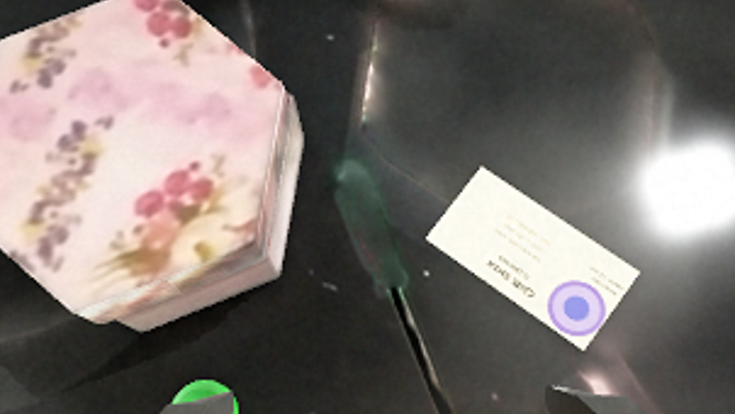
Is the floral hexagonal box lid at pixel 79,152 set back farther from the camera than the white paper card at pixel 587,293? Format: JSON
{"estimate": false}
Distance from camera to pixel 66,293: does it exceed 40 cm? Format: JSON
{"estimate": false}
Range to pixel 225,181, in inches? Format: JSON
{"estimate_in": 11.2}
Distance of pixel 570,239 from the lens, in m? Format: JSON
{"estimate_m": 0.347}
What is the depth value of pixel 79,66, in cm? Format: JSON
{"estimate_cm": 30.2}
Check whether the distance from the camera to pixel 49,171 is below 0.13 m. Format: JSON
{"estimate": false}
